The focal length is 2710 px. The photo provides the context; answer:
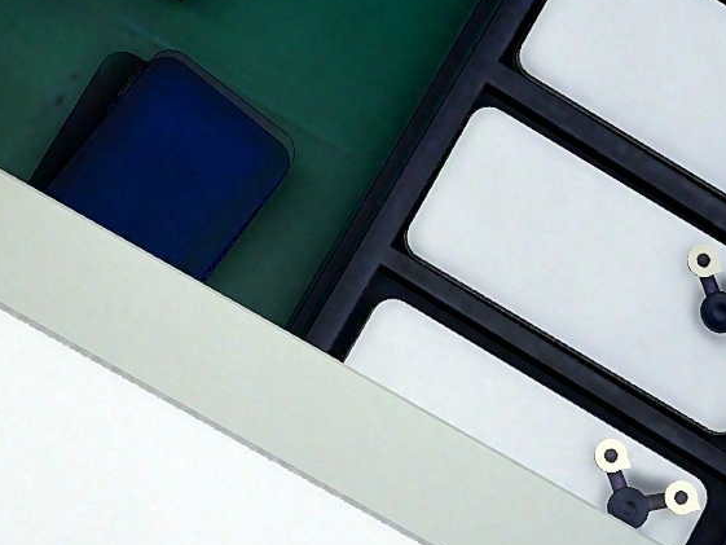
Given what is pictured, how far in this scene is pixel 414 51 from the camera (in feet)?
3.859

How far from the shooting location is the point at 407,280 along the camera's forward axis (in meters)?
1.103

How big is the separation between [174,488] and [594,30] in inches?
19.38

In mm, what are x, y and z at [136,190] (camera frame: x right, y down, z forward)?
(-93, -33, 1114)

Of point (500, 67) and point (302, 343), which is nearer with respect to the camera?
point (302, 343)

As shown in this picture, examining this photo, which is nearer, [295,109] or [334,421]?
[334,421]

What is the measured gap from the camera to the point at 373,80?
3.841 feet

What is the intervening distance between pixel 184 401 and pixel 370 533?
5.9 centimetres

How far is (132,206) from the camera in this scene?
1113 millimetres

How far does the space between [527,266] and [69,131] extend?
7.89 inches

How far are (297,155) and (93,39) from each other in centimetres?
9.9

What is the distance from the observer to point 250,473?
0.696 metres

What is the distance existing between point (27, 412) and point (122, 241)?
5.0cm

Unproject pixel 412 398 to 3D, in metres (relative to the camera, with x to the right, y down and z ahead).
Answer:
(0.020, 0.051, 1.096)

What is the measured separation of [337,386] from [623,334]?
1.415 ft

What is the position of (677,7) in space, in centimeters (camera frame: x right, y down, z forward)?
(13.3, -11.2, 114.4)

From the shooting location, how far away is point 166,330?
0.695 meters

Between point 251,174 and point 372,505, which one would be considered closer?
point 372,505

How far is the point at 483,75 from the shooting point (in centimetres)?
112.2

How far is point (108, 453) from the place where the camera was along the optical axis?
69.0cm

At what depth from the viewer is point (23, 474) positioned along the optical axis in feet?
2.247
